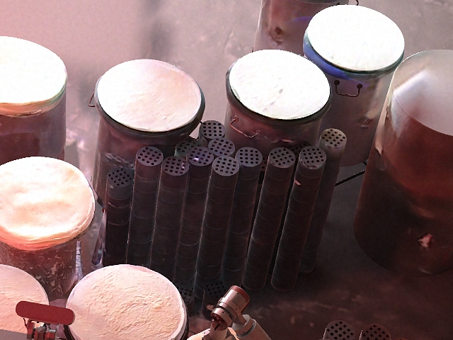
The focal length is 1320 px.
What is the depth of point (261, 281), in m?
5.383
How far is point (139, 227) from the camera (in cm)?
507.4
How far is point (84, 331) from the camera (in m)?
4.180
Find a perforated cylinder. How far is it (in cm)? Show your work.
Pixel: (336, 144)
Endpoints: (327, 160), (335, 128)
Apparent size = sqrt((335 - 327)^2 + (160 - 128)^2) = 33 px
Actual size: about 12.5 cm
Distance = focal length * actual size / apparent size = 1320 * 12.5 / 33 = 500.0 cm
